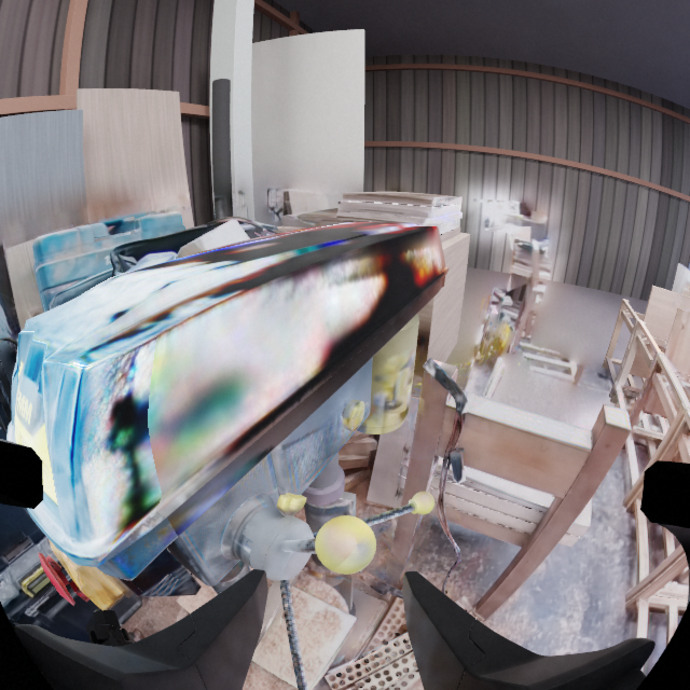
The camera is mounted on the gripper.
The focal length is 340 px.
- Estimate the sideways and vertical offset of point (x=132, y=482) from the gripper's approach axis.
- left by 8.0cm and up by 2.5cm
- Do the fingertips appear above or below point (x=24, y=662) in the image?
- above
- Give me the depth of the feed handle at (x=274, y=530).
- approx. 23.7cm
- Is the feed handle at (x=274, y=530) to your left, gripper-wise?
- yes
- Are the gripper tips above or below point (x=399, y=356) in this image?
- below
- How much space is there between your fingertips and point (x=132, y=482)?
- approx. 8.6cm
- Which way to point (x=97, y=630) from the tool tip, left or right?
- left
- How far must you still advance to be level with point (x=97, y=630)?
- approx. 9.2cm
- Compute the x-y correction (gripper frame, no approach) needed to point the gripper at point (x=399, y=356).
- right by 7.3cm and up by 6.1cm
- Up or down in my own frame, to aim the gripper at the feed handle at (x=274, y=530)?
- down
